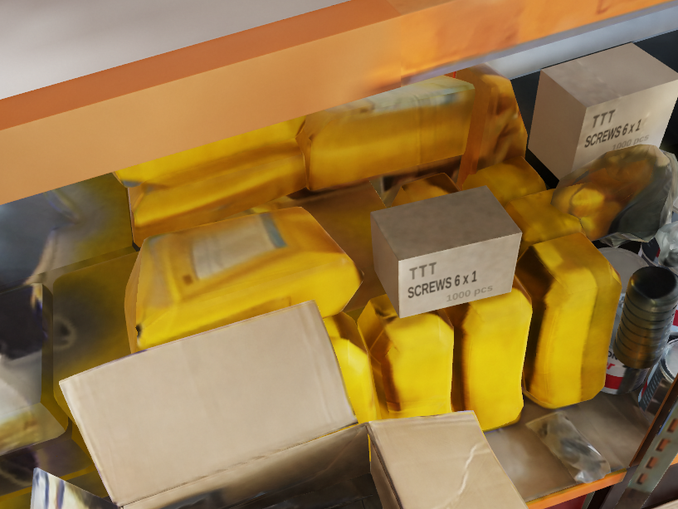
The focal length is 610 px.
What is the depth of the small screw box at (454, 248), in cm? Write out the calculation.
Real span ≈ 18.8 cm
Opposite edges: (374, 267), (521, 233)
Span in pixels = √((521 - 374)² + (267 - 233)²) = 151 px
Depth = focal length × real span / span in pixels = 610 × 18.8 / 151 = 75.9 cm
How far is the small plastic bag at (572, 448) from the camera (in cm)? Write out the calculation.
Real span ≈ 11.6 cm
Opposite edges: (546, 417), (598, 479)
Span in pixels = √((598 - 546)² + (479 - 417)²) = 81 px
Depth = focal length × real span / span in pixels = 610 × 11.6 / 81 = 87.4 cm
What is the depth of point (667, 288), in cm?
78.4
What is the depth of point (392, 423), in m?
0.76
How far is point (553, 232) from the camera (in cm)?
86.3
